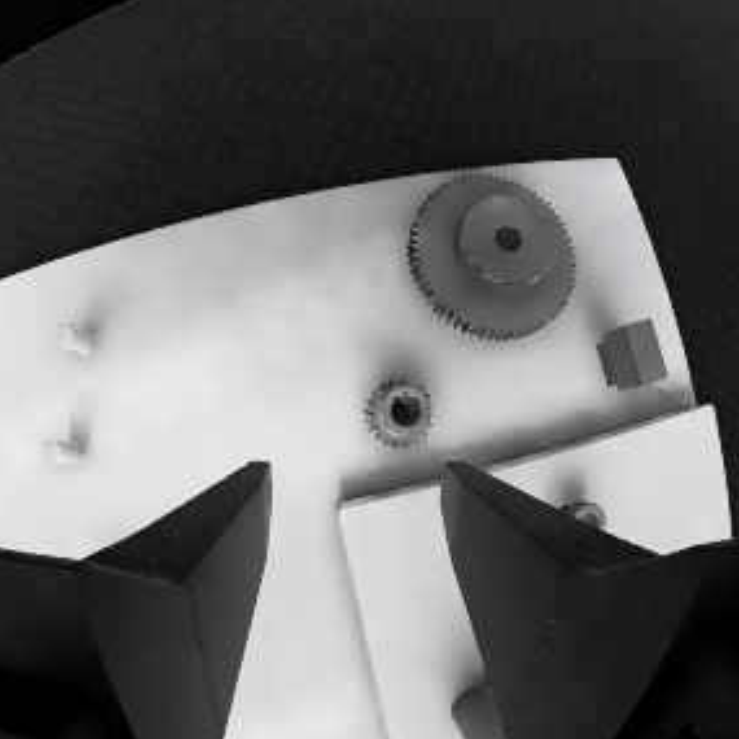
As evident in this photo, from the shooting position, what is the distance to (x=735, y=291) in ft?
0.659

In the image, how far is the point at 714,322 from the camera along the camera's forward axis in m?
0.197

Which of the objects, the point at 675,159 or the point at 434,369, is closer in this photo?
the point at 434,369

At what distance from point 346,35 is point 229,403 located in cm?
17.7

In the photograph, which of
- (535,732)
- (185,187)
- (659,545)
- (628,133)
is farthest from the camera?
(628,133)

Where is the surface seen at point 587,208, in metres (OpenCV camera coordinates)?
(0.091, -0.066, 0.191)

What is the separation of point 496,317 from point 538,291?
0.019 m

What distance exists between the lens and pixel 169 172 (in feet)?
0.612

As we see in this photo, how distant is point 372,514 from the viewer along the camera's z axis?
0.152m

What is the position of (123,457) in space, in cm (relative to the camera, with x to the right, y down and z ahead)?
(-8.6, 3.1, 16.1)

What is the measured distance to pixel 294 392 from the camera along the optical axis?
0.557ft

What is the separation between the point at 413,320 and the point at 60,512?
0.480ft

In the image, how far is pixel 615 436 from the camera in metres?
0.163

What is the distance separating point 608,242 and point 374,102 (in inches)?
4.47

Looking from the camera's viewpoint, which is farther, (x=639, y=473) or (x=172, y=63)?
(x=172, y=63)

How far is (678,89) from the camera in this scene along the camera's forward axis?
0.218m

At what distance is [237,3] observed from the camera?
0.200 metres
